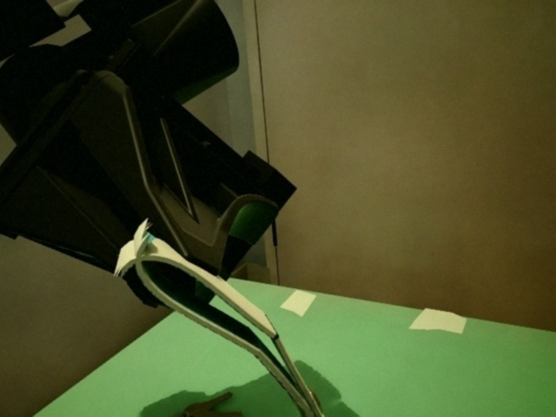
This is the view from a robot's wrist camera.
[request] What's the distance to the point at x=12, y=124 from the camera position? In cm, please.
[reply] 24.9 cm
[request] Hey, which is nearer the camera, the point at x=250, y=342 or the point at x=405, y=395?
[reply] the point at x=250, y=342
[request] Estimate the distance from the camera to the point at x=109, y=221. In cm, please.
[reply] 15.6 cm
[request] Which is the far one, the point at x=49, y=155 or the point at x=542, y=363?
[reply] the point at x=542, y=363
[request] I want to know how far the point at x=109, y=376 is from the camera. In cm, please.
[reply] 48.1 cm
